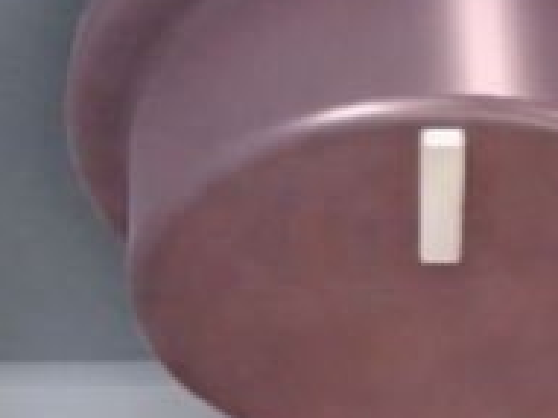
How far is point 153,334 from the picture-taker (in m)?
0.092

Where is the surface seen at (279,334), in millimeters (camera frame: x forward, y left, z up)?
(91, 0, -8)

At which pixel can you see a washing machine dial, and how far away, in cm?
[404, 235], 8.3 cm

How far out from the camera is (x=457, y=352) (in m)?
0.092

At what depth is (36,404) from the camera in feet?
0.446

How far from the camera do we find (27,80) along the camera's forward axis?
0.102m

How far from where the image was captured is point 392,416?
0.323ft

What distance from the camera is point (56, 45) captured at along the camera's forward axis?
0.325 ft

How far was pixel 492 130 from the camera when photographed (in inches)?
2.96

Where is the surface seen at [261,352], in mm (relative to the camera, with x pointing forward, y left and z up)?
(93, 1, -9)

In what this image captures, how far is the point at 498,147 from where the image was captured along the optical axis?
7.6 centimetres
